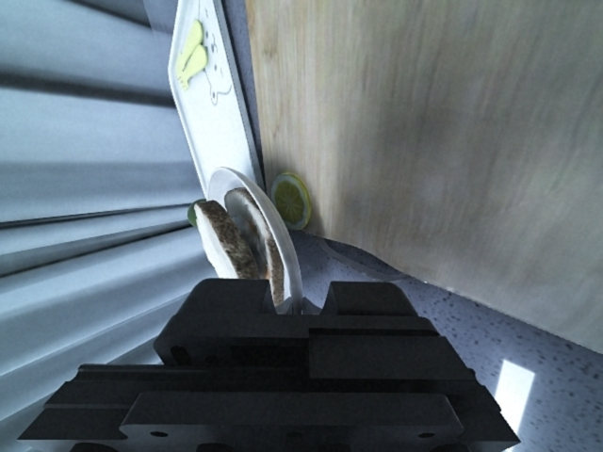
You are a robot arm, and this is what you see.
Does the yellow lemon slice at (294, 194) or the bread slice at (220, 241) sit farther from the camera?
the yellow lemon slice
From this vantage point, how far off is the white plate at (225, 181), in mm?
198 millimetres
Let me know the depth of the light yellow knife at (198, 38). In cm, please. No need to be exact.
23 centimetres
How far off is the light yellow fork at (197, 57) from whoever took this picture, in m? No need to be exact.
0.24 metres
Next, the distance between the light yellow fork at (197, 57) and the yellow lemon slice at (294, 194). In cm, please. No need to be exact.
26 centimetres
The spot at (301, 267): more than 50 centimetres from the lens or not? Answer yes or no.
no
